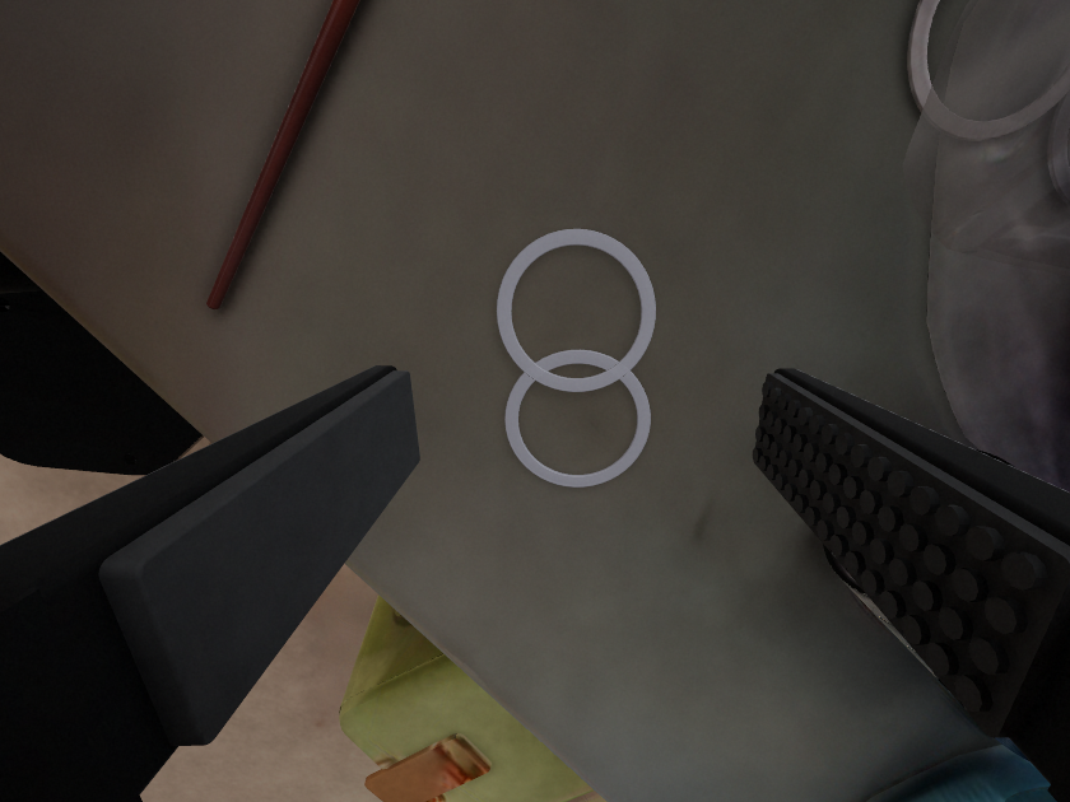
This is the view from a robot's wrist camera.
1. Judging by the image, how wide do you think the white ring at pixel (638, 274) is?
5.9 centimetres
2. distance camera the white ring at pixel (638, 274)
16.7 centimetres
